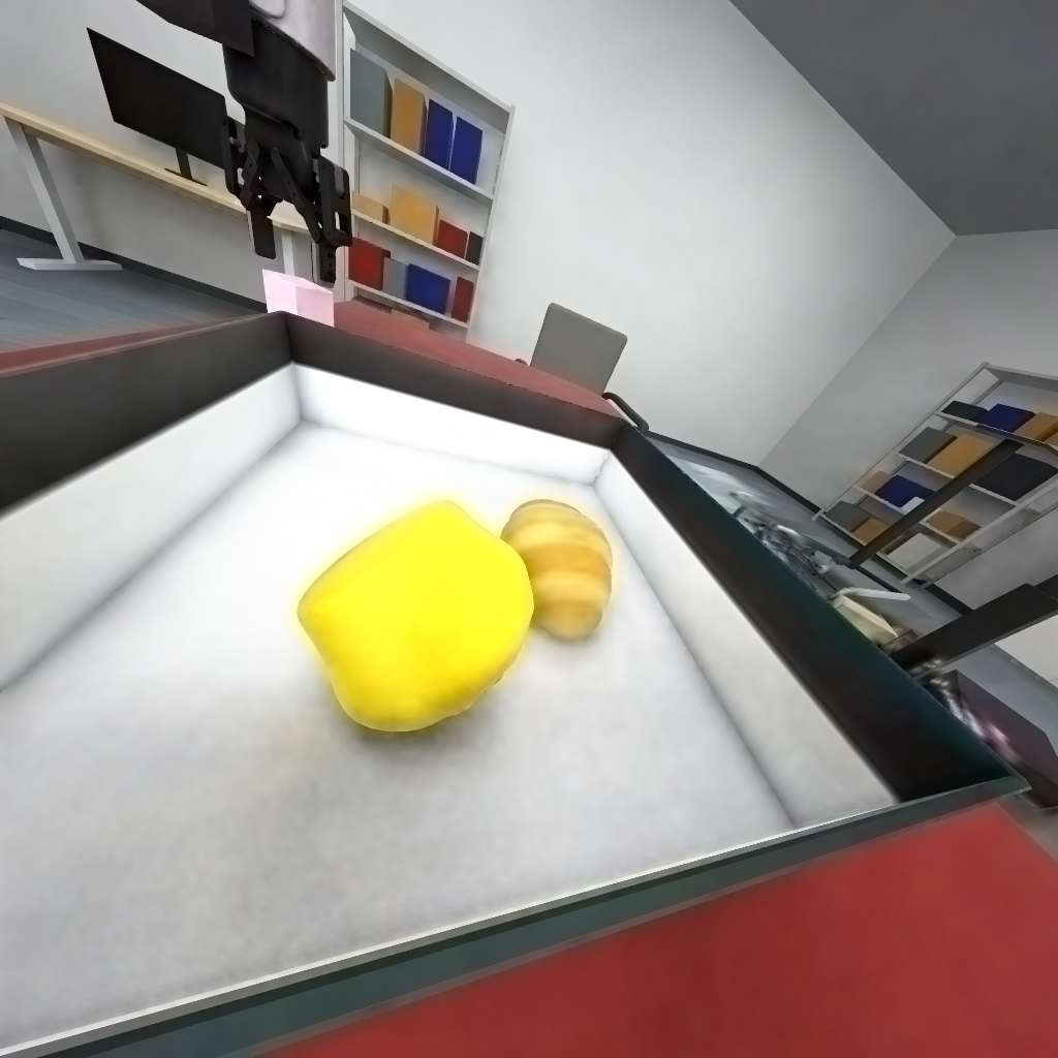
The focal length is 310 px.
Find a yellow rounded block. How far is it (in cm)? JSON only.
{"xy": [397, 618], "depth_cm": 7.1}
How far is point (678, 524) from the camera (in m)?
0.191
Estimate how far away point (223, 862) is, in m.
0.070
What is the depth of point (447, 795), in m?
0.091
